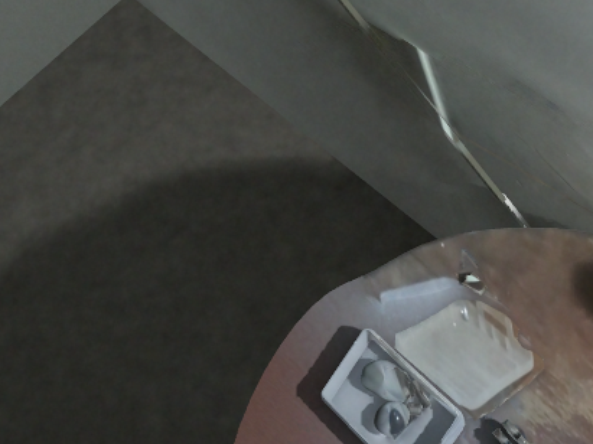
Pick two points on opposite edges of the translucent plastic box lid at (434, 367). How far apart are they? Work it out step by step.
True size ≈ 26.4 cm
Edge pixels: (360, 439), (494, 309)
Size in the image = sqrt((494 - 360)^2 + (439 - 309)^2) = 187 px
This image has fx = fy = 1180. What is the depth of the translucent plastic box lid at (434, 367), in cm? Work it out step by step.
Depth = focal length * true size / size in the image = 1180 * 26.4 / 187 = 166.6 cm
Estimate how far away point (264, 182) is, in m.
2.783
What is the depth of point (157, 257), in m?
2.740
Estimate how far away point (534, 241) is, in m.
1.751
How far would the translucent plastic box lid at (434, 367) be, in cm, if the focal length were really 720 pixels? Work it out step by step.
Depth = focal length * true size / size in the image = 720 * 26.4 / 187 = 101.6 cm
